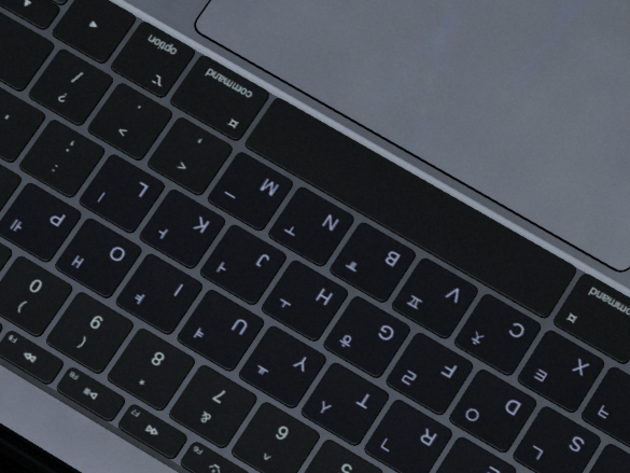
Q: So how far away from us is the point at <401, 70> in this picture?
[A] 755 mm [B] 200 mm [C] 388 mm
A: [A] 755 mm
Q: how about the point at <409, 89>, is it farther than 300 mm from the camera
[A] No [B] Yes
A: [B] Yes
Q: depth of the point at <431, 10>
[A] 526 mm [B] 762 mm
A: [B] 762 mm
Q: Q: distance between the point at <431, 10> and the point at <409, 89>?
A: 24 mm
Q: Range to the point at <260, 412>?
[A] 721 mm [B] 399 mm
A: [A] 721 mm
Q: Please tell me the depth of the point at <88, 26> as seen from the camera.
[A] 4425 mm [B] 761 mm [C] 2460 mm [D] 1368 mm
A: [B] 761 mm
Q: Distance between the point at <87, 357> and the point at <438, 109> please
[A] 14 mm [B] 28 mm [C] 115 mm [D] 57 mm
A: [C] 115 mm
